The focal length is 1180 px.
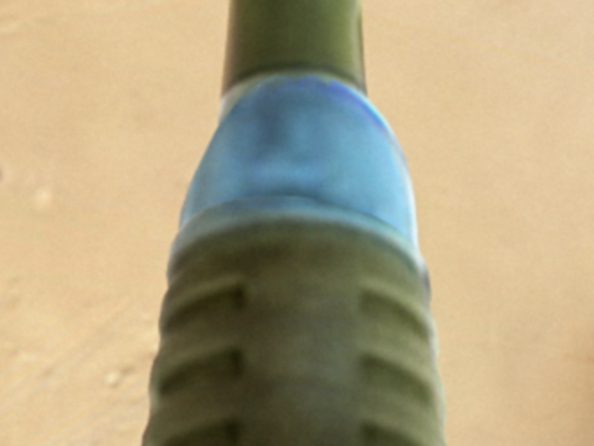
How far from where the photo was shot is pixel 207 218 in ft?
0.395

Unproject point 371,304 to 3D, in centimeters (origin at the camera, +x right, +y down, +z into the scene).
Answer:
(0.7, 0.8, 11.4)

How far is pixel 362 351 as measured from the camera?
11.0 centimetres

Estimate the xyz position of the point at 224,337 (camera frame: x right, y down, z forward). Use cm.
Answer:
(-0.7, 1.1, 11.0)

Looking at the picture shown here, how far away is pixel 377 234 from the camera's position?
120mm

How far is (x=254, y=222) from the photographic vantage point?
0.386 ft

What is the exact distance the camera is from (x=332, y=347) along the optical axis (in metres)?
0.109

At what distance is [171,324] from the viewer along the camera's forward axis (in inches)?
4.60

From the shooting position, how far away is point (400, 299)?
0.117m

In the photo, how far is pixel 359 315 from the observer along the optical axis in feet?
0.369

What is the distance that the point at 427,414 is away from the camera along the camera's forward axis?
0.111 m
